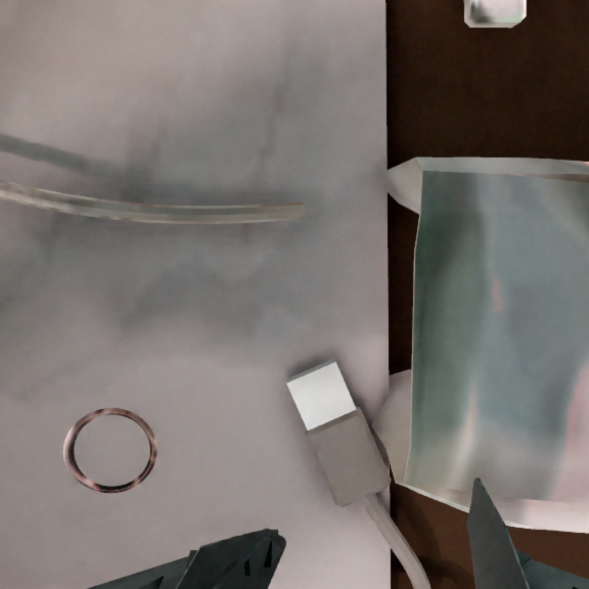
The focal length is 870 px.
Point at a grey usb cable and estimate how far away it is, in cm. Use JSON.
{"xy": [329, 431], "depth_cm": 19.6}
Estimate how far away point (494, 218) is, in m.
0.156
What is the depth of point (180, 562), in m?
0.105
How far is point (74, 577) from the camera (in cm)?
19.9
